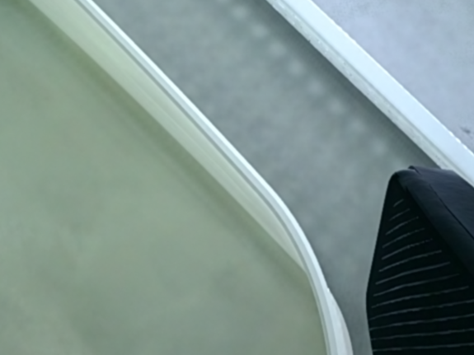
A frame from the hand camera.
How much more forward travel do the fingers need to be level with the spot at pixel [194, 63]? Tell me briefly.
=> Something like 201 millimetres.
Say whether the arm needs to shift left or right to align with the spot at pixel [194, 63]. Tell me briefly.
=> Right, judging by the image.
